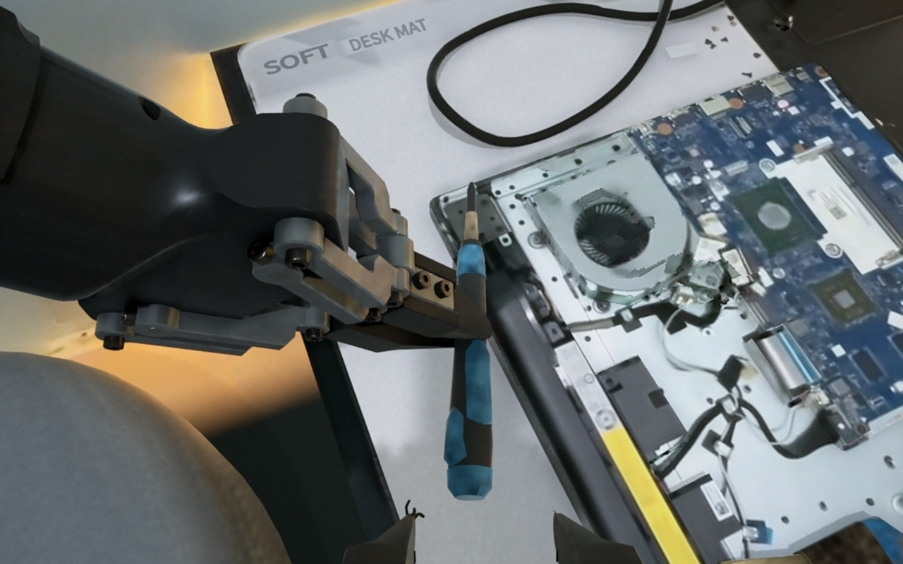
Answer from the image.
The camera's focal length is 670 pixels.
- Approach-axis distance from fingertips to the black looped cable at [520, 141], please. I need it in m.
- Roughly 0.218 m
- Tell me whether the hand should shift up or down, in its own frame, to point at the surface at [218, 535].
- Down
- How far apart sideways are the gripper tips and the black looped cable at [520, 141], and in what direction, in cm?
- Right by 3.2 cm
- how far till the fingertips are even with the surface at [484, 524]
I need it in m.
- Roughly 0.118 m
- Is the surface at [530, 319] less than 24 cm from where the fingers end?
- Yes
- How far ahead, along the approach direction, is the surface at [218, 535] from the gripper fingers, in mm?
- Roughly 212 mm
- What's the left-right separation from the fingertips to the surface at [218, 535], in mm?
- Left by 144 mm
